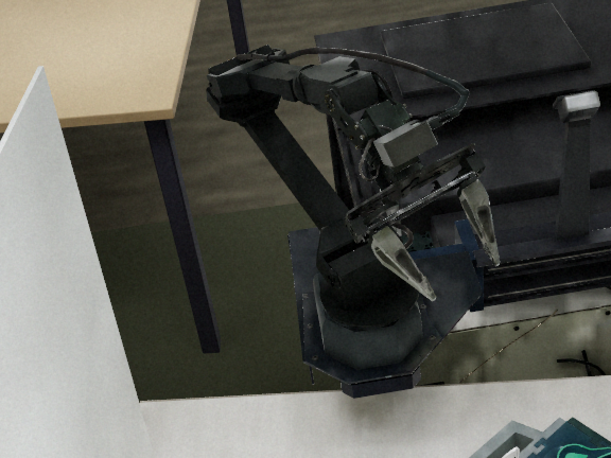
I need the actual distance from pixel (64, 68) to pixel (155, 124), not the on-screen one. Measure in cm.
28

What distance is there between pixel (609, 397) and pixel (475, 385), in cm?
17

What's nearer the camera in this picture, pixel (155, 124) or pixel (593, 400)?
pixel (593, 400)

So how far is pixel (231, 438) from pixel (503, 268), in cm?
44

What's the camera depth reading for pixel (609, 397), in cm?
135

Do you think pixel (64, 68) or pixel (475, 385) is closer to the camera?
pixel (475, 385)

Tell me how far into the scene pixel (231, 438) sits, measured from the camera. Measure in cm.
136

